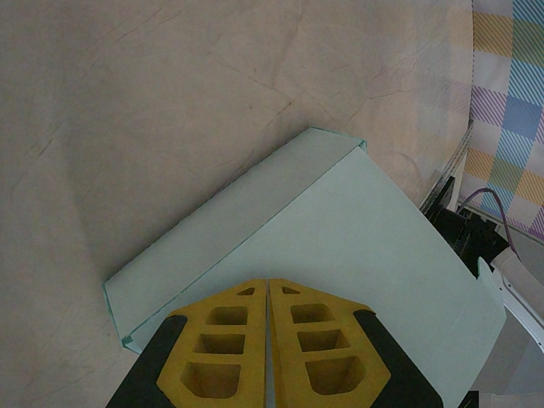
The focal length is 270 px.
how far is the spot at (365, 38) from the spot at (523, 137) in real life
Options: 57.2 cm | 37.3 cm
57.2 cm
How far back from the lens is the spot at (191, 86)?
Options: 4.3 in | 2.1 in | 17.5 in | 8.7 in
4.3 in
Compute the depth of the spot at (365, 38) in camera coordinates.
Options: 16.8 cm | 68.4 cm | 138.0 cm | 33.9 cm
16.8 cm
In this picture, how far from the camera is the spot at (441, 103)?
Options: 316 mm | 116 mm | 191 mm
316 mm
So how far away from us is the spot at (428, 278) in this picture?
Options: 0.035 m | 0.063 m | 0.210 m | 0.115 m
0.115 m
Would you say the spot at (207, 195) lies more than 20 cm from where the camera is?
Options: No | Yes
No
